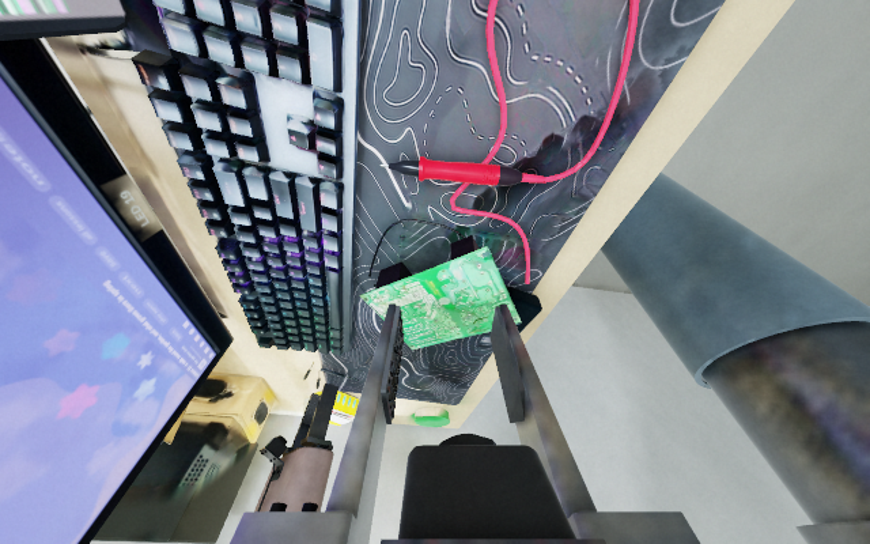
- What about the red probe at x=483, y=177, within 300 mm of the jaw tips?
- Yes.
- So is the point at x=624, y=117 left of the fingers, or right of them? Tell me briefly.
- Should be right.
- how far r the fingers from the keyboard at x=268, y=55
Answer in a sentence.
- I'd put it at 191 mm.
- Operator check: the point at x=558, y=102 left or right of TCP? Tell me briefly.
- Right.
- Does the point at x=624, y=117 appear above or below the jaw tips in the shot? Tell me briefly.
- In the shot, the point at x=624, y=117 is above the jaw tips.
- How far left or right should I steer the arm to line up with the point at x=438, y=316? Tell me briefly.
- 3 mm left or so.
